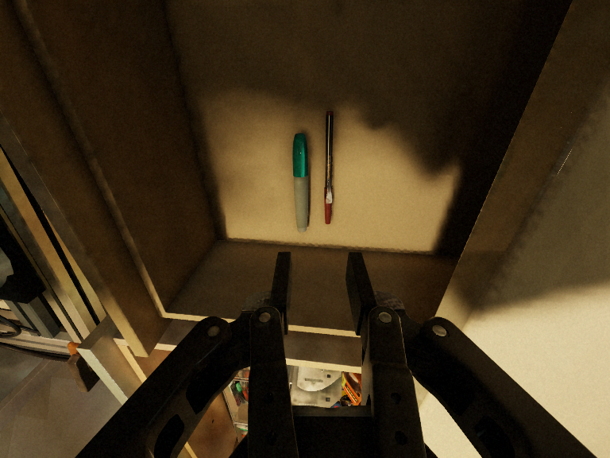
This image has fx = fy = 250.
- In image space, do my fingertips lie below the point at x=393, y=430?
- No.
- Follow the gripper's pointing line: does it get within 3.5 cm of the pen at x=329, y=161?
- yes
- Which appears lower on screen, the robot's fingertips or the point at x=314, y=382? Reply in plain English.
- In the photo, the point at x=314, y=382 appears lower than the robot's fingertips.
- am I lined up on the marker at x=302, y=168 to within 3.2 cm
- yes
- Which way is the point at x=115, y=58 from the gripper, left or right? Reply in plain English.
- Left!
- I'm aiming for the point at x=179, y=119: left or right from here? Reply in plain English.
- The point at x=179, y=119? left.
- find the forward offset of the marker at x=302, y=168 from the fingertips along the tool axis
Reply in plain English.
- 20 cm ahead.
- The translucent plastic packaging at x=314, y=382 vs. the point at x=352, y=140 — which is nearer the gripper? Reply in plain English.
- The point at x=352, y=140.
